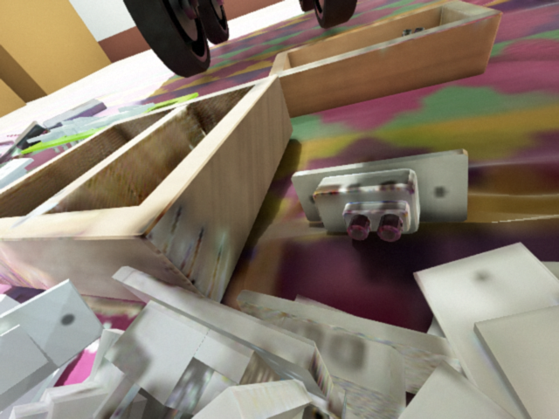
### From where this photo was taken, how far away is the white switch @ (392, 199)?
69 millimetres.

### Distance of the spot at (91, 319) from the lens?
80 millimetres.

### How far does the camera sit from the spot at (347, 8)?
329 millimetres.

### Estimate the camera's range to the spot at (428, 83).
182 millimetres.

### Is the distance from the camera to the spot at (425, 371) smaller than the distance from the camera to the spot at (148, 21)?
Yes.

